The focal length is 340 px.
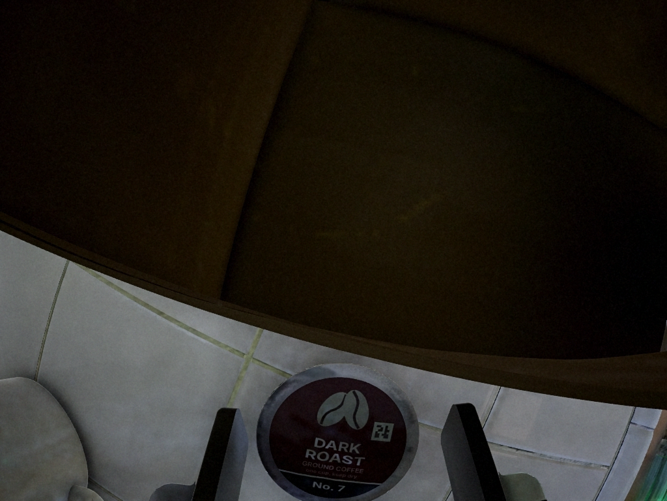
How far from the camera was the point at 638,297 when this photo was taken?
14.4 centimetres

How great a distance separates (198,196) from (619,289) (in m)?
0.211

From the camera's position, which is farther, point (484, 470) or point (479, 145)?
point (479, 145)

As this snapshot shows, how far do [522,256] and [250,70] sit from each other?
5.56 inches

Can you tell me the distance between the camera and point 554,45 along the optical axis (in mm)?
151

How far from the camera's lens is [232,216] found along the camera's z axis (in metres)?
0.133

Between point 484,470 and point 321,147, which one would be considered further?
point 321,147

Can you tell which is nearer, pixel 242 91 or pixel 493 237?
pixel 242 91

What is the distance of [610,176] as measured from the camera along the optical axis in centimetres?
15.6

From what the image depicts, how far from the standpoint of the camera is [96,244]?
0.054 meters

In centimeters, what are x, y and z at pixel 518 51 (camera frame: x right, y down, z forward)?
(11.7, -12.5, 16.8)

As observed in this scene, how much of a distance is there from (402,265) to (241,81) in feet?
0.317

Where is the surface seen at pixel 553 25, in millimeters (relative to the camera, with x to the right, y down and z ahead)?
(127, -129, 137)

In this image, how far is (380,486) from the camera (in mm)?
90

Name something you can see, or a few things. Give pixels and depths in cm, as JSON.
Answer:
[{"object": "small white cup", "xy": [302, 450], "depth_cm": 9.1}]

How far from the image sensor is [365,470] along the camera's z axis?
90 mm

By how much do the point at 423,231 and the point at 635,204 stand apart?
152 mm

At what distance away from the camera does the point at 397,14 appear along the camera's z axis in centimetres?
16.9
